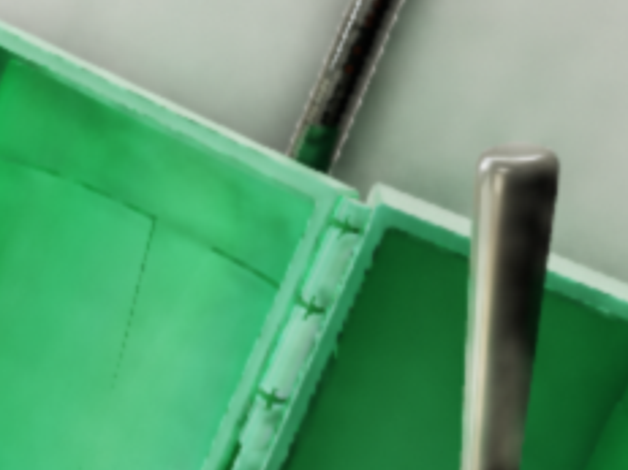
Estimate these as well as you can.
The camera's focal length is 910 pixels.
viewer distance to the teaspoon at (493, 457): 0.103 meters
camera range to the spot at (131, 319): 0.187 meters
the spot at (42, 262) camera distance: 0.188 meters
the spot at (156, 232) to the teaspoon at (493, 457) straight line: 0.100 meters
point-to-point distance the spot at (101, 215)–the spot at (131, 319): 0.021 meters
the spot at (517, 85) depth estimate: 0.187 meters
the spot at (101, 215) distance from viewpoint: 0.186 meters
